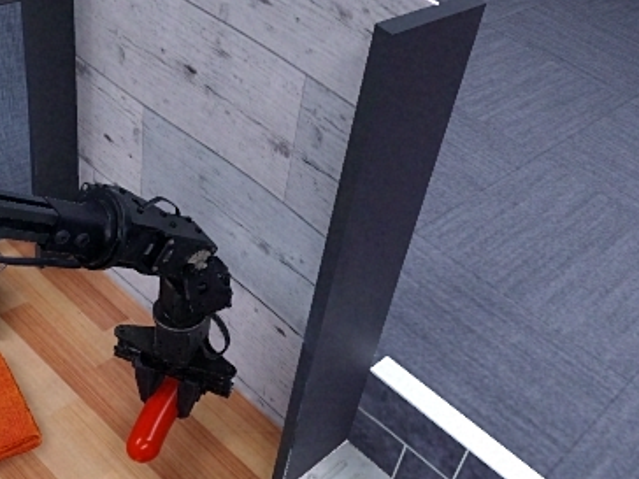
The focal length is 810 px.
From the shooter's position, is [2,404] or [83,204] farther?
[2,404]

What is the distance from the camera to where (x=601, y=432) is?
1.573 metres

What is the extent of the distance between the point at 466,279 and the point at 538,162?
0.635 metres

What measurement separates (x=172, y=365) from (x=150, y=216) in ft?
0.490

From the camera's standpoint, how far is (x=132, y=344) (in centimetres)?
63.1

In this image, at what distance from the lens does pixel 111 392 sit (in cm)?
71.7

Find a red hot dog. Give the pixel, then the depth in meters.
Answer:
(151, 439), 0.620 meters

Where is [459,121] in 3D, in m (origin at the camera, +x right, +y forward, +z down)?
(0.419, 2.430, -0.351)

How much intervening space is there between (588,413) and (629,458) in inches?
4.73

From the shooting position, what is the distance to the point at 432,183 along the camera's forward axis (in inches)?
84.72

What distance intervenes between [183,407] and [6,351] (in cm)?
19.1

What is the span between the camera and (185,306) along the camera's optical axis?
0.580 meters

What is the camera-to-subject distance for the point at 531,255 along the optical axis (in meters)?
1.984

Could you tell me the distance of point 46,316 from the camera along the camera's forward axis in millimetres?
772

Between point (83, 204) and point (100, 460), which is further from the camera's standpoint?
point (100, 460)

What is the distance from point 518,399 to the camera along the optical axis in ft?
5.266

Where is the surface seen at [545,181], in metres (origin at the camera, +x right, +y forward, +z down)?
(0.635, 2.259, -0.162)
